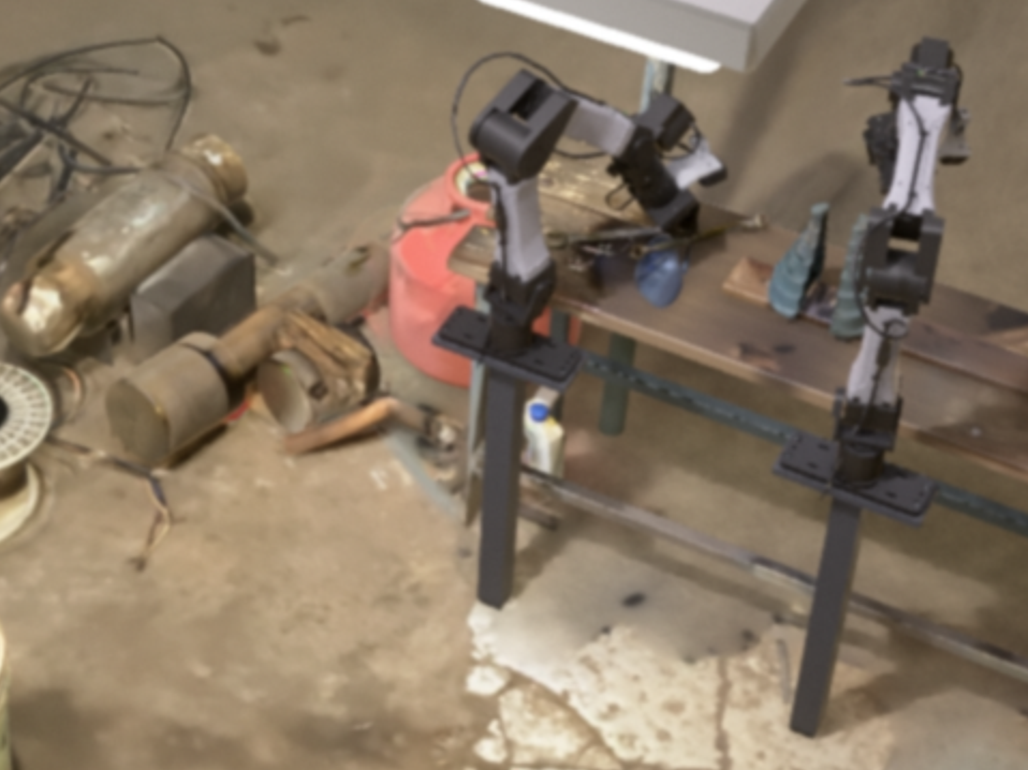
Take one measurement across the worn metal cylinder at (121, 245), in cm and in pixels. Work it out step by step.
Real size ≈ 15.0 cm
Edge pixels: (90, 210), (148, 276)
Size in pixels = √((148 − 90)² + (276 − 210)²) = 88 px
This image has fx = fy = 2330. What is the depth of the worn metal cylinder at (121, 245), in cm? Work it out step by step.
Depth = focal length × real size / size in pixels = 2330 × 15.0 / 88 = 397.2 cm
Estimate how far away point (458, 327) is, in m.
3.290
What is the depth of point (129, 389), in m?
3.737
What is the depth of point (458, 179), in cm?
391.9
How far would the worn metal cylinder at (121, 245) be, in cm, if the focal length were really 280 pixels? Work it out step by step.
Depth = focal length × real size / size in pixels = 280 × 15.0 / 88 = 47.7 cm
